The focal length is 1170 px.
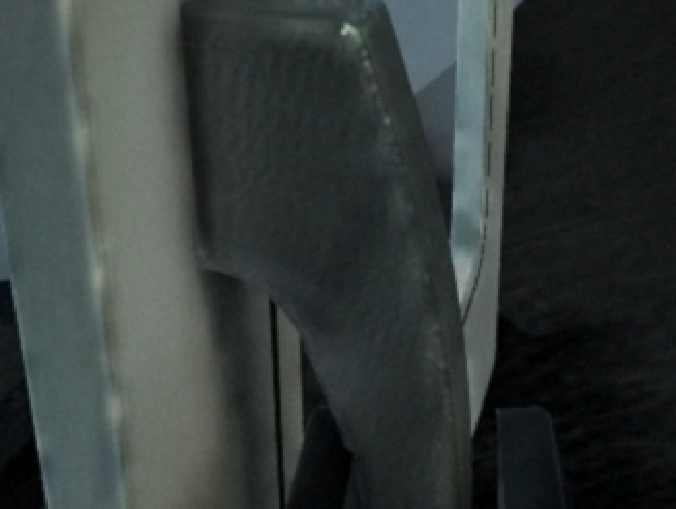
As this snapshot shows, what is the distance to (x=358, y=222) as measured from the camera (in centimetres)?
11.8

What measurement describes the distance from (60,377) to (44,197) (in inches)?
0.70

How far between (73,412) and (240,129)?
0.031 metres

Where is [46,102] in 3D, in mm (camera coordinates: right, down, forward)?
(-23, -12, 99)

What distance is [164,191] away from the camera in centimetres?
11.6

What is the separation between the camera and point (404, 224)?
0.383 feet

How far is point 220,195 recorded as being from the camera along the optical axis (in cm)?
12.1

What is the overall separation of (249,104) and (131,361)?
2.7 cm

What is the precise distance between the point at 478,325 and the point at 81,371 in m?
0.270

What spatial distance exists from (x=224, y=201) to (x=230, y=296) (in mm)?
19

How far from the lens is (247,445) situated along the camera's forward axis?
0.148m

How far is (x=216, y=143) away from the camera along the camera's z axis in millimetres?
118

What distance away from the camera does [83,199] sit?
0.101 meters

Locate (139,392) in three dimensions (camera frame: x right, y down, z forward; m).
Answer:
(-0.019, 0.013, 0.114)

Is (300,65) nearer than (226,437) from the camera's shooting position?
Yes

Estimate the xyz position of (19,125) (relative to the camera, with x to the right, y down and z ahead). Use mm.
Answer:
(-26, -10, 100)

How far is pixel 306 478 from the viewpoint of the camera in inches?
4.91

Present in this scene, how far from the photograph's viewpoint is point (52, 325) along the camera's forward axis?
108 mm
